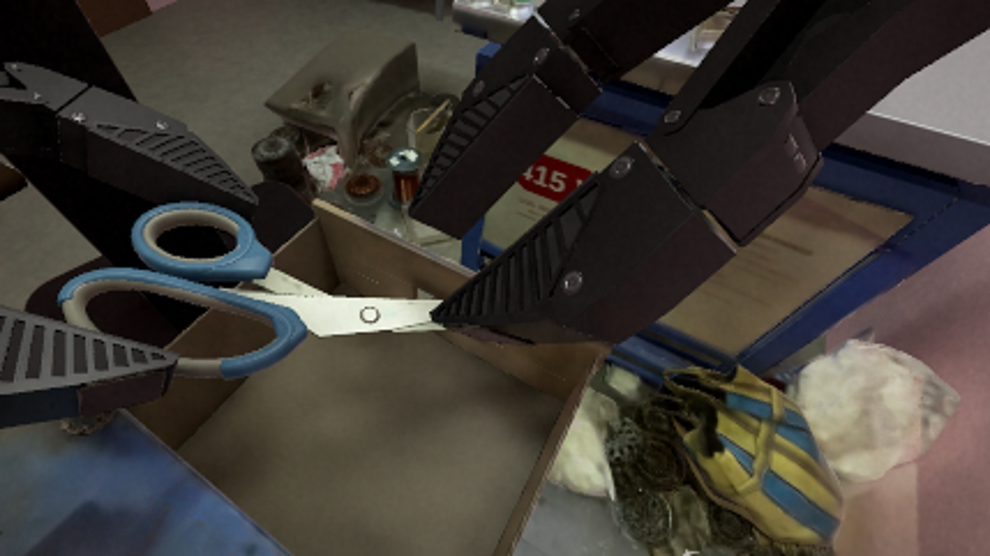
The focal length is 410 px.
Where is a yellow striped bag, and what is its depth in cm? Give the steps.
Position in the image: (744, 421)
Opposite edges: (703, 486), (805, 420)
Size in the image = √((805 - 703)² + (486 - 420)²) = 121 px
Physical size ≈ 20.6 cm
Distance = focal length × physical size / size in the image = 410 × 20.6 / 121 = 69.8 cm
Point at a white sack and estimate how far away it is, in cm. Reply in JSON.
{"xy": [864, 430], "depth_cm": 70.4}
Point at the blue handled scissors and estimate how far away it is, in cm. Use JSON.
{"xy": [303, 303], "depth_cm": 16.7}
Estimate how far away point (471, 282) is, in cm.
12.0
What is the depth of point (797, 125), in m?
0.074
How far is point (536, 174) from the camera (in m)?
0.715
